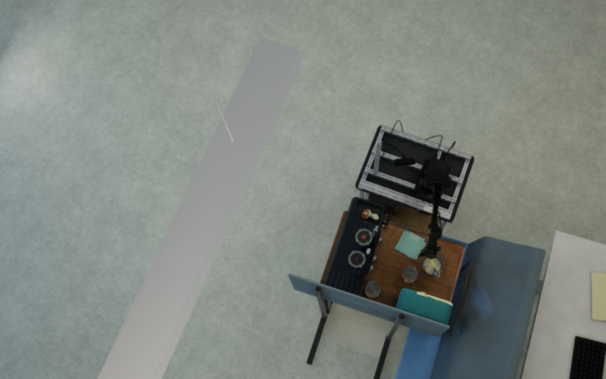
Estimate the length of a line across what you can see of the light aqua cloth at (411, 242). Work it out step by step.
Physical size ≈ 10.8 cm
Edge pixels: (405, 254), (416, 235)
Apparent size = √((416 − 405)² + (254 − 235)²) = 22 px
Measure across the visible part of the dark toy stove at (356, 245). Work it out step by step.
Physical size ≈ 17.5 cm
Edge pixels: (338, 239), (374, 251)
Apparent size = √((374 − 338)² + (251 − 239)²) = 38 px
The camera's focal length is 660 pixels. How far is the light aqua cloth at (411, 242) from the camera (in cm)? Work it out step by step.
Distance = focal length × physical size ÷ apparent size = 660 × 10.8 ÷ 22 = 324.0 cm
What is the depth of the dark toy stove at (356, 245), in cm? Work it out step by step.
Distance = focal length × physical size ÷ apparent size = 660 × 17.5 ÷ 38 = 303.9 cm
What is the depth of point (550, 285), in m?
2.937
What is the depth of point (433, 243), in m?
2.776
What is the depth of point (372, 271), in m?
3.037
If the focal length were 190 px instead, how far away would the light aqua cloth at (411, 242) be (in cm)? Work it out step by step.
Distance = focal length × physical size ÷ apparent size = 190 × 10.8 ÷ 22 = 93.3 cm
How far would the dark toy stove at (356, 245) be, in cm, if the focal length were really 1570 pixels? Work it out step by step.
Distance = focal length × physical size ÷ apparent size = 1570 × 17.5 ÷ 38 = 723.0 cm
